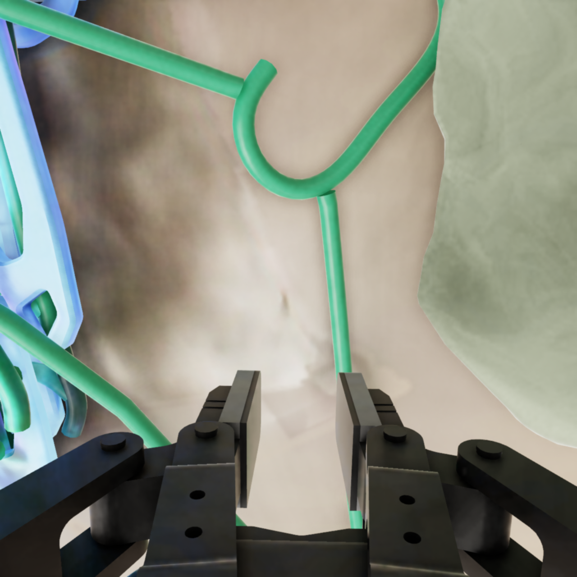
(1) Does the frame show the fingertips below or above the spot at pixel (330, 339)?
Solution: below
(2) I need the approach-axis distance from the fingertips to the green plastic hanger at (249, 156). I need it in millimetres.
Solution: 39
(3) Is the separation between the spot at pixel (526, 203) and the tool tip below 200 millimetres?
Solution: yes
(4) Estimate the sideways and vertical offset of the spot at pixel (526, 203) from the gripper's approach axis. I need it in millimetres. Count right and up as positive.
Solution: 78, 58
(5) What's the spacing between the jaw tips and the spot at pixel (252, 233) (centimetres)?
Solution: 8.9
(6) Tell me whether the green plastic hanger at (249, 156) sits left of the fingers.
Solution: yes
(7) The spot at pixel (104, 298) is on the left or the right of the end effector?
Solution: left
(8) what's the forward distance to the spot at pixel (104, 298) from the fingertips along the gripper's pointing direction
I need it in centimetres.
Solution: 7.5
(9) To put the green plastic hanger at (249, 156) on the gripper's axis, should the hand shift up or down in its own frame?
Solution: up
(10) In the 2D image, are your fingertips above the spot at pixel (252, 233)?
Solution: no
